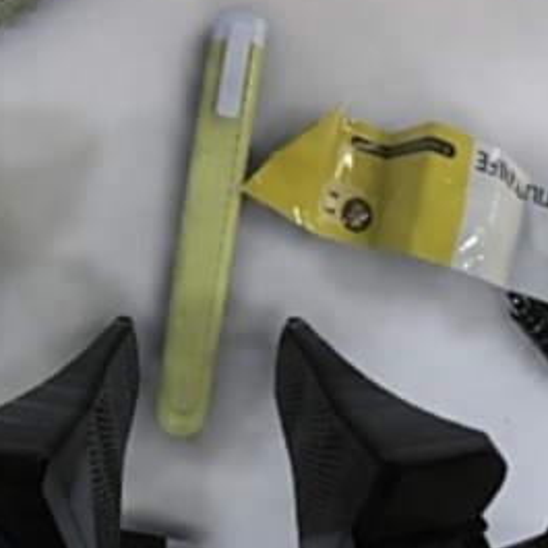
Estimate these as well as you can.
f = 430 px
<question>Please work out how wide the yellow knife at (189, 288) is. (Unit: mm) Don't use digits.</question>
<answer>fourteen millimetres</answer>
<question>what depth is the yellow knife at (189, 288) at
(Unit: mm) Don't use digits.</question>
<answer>one hundred sixteen millimetres</answer>
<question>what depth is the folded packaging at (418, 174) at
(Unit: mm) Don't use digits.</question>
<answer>one hundred seven millimetres</answer>
